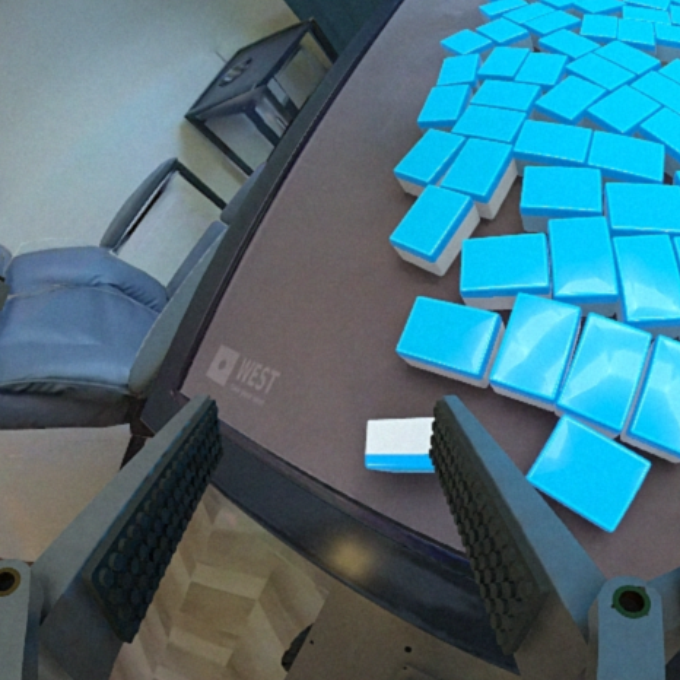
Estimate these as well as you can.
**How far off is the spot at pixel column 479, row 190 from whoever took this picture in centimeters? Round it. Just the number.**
22

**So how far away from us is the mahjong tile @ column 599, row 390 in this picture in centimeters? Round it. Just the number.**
15

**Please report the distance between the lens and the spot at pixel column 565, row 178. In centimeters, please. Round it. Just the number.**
19

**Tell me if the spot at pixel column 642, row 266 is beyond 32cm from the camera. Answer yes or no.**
no

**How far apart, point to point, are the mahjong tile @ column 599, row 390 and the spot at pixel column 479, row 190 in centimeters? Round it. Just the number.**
14

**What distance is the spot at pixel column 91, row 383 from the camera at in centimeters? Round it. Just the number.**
48

